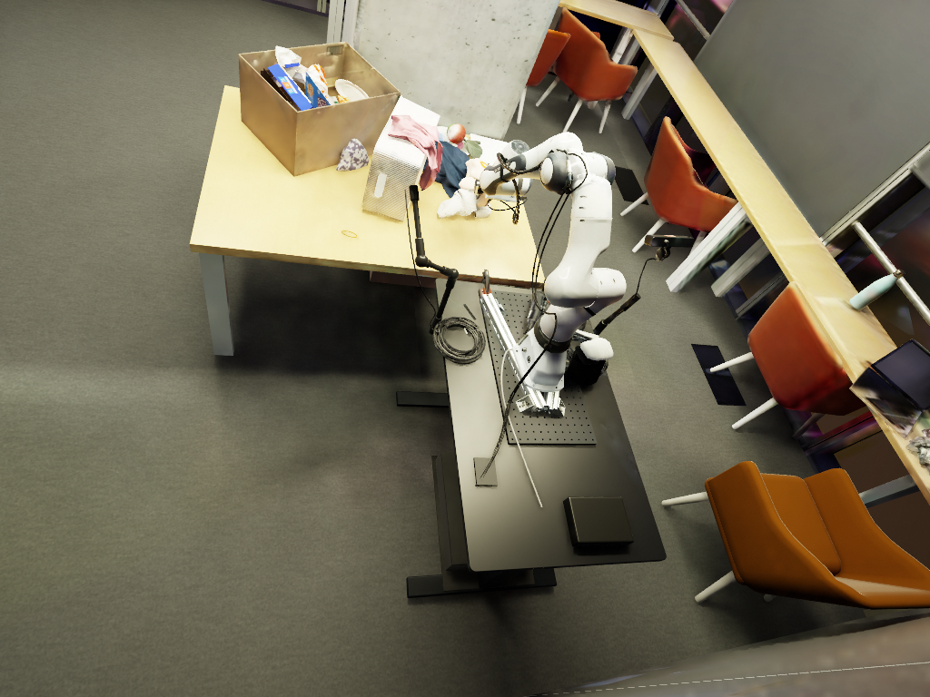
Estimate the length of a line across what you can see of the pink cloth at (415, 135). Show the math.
True size ≈ 24.5 cm
Opposite edges: (403, 115), (436, 171)
Size in the image = √((436 - 403)² + (171 - 115)²) = 65 px
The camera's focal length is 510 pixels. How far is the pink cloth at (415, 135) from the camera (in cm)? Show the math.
Distance = focal length · true size / size in the image = 510 · 24.5 / 65 = 192.2 cm
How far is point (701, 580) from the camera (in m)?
2.317
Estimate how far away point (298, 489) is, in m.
2.012
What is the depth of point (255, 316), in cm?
239.3
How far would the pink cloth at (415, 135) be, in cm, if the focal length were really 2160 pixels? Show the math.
Distance = focal length · true size / size in the image = 2160 · 24.5 / 65 = 814.2 cm
